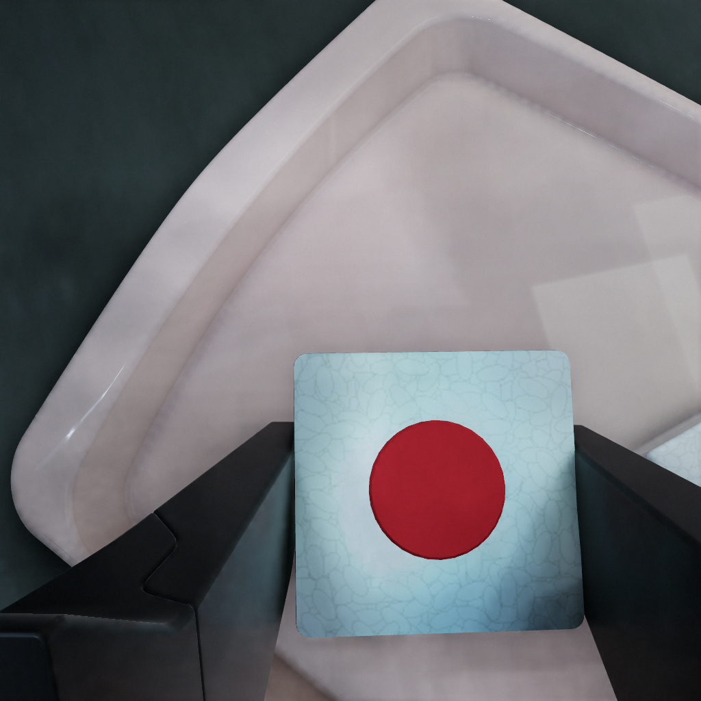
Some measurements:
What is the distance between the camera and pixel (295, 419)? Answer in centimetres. 9.7 cm
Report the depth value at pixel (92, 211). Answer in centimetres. 16.1 cm
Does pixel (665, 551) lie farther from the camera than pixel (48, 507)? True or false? False
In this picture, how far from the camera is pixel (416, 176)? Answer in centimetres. 16.0 cm
